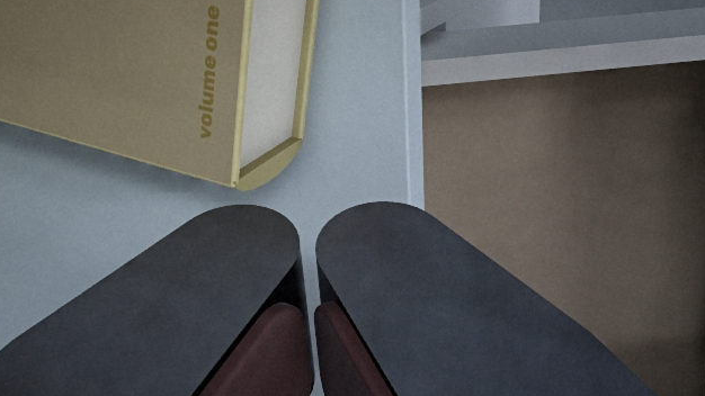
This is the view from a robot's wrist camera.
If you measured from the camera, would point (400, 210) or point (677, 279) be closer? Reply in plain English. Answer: Point (400, 210) is closest.
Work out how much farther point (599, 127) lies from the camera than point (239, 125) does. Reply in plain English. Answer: Close to 31.2 cm.
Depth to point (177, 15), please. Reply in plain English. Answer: Roughly 18.3 cm.
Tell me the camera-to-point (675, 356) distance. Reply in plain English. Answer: It's about 55.6 cm away.
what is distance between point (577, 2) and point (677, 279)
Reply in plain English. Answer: approx 44.3 cm
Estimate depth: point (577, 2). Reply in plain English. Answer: Estimated at 87.8 cm.
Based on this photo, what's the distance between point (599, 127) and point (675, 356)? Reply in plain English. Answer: Around 18.4 cm, point to point.
